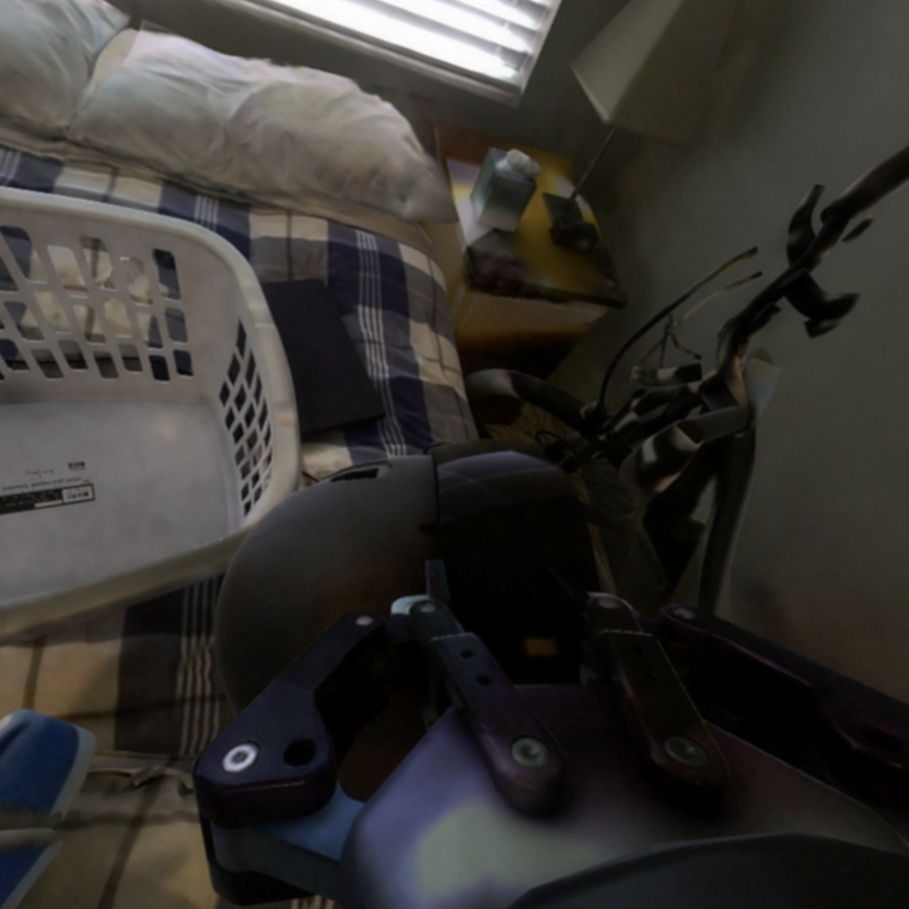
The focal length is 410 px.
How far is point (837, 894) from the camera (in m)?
0.03
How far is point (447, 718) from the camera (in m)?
0.08
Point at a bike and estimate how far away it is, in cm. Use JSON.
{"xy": [665, 496], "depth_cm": 81.9}
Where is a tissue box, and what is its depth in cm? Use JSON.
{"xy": [502, 185], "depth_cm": 98.6}
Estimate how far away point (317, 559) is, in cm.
19.0
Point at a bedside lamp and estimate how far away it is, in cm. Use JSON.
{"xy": [651, 61], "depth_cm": 84.0}
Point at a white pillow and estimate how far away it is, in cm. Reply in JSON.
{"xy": [324, 136], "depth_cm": 90.8}
